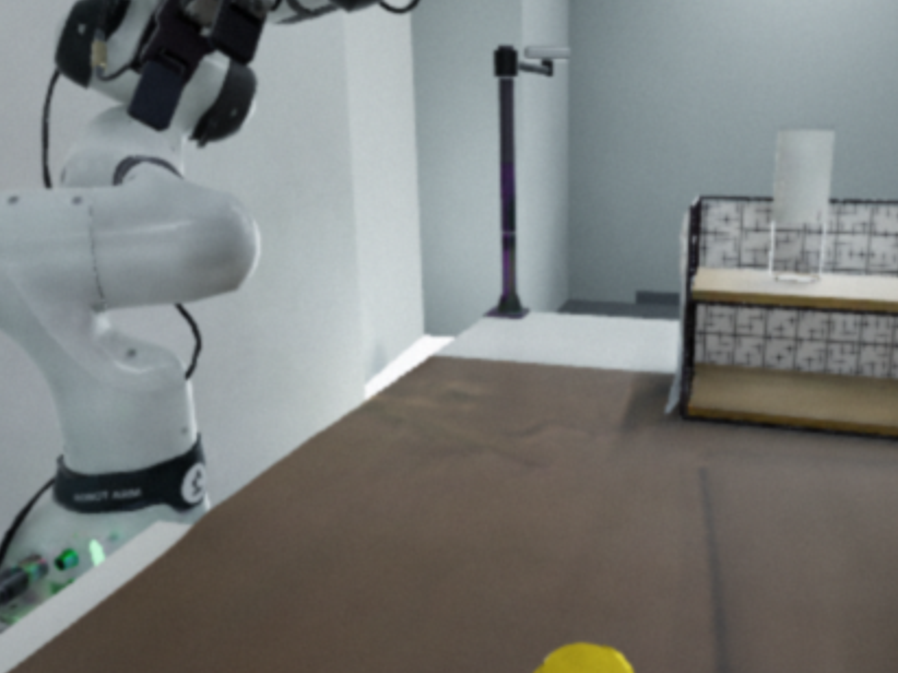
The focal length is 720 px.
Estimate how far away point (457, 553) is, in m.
0.551
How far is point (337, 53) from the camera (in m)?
1.823
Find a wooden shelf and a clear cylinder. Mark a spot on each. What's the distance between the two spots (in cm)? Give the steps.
Wooden shelf: at (879, 285), depth ≈ 84.1 cm
Clear cylinder: at (796, 154), depth ≈ 81.4 cm
Offset across the image ≈ 18.3 cm
Depth offset = 84.1 − 81.4 = 2.7 cm
Straight-line distance = √(offset across the image² + depth offset²) = √(18.3² + 2.7²) = 18.5 cm
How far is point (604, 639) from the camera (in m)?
0.463
